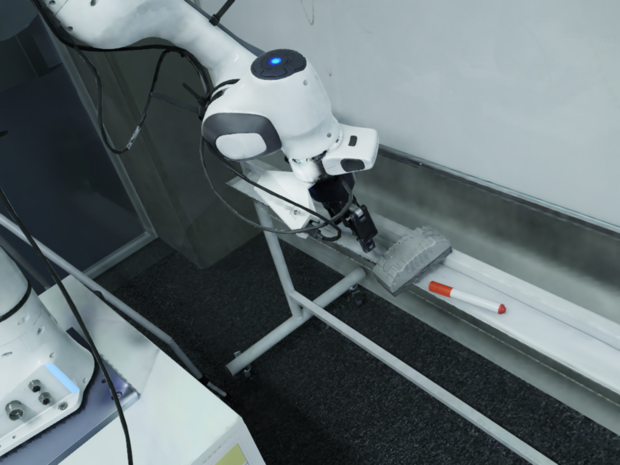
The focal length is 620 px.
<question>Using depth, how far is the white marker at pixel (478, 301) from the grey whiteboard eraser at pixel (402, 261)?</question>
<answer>roughly 141 millimeters</answer>
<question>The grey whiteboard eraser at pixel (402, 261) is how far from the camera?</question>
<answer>roughly 1058 millimeters</answer>
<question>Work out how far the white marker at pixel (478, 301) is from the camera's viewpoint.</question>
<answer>roughly 1011 millimeters</answer>
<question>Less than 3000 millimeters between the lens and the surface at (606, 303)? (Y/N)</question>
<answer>Y</answer>
